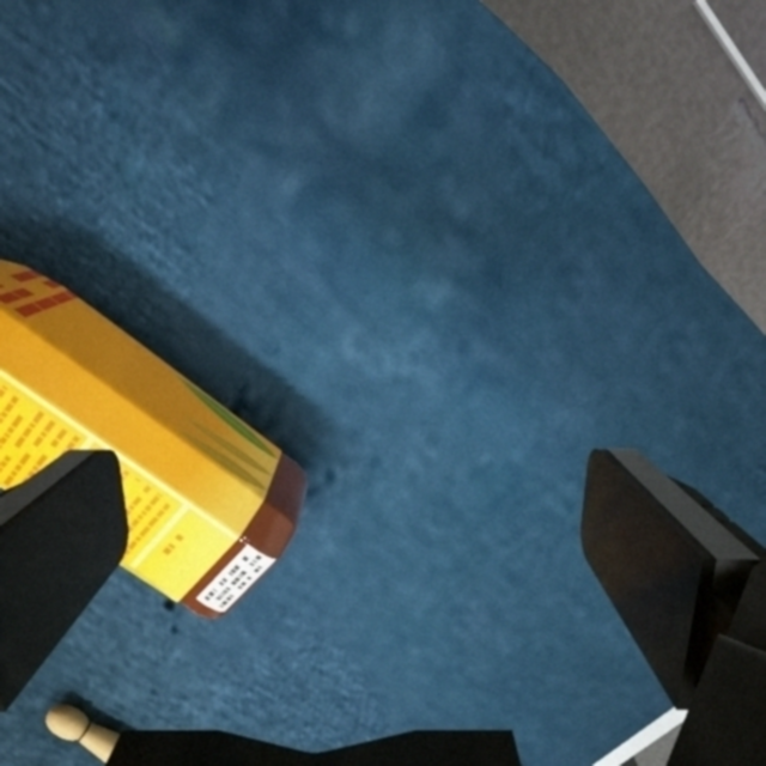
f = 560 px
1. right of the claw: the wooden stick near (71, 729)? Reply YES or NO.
NO
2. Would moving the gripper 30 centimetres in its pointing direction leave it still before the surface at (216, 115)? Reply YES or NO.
NO
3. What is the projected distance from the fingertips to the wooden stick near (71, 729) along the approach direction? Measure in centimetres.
13.9
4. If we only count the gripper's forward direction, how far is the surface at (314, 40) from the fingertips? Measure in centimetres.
13.3
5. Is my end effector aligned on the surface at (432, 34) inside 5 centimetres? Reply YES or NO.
NO
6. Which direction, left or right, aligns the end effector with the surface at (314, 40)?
left
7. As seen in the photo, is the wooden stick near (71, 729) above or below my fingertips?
below
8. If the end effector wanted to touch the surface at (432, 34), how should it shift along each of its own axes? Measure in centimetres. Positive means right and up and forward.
(2.3, 11.5, 13.3)
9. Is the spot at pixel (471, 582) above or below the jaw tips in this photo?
below
